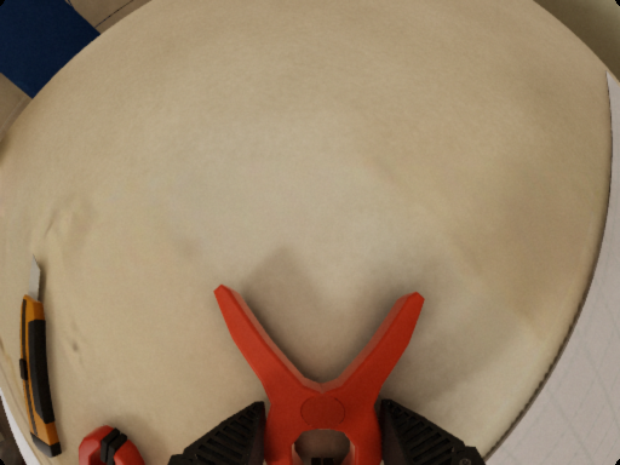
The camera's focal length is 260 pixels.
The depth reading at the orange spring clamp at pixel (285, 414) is 94 millimeters.
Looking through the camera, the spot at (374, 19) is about 202 millimeters away.
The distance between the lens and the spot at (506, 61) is 194 millimeters.
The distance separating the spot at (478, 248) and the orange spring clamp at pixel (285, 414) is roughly 139 millimeters.
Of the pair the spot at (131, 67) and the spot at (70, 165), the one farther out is the spot at (131, 67).
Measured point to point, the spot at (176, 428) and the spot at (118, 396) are 45 millimeters apart.
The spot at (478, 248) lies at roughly 137 millimeters from the camera.
